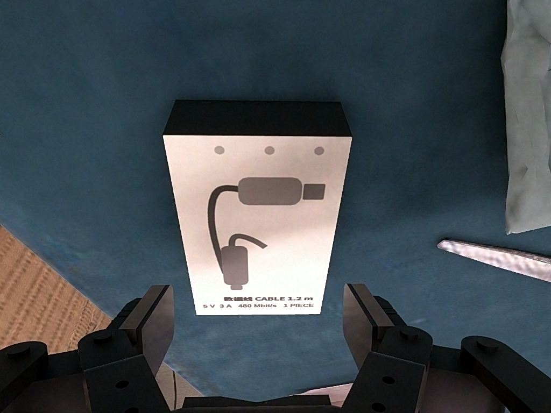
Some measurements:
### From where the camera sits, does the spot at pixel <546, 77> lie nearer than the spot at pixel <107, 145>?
Yes

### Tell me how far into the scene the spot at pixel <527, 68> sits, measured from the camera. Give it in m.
0.132m

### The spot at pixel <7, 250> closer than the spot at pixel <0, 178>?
No

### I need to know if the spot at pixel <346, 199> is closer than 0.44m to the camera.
Yes

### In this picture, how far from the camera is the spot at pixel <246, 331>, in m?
0.268m

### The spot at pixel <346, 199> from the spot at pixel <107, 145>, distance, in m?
0.114m

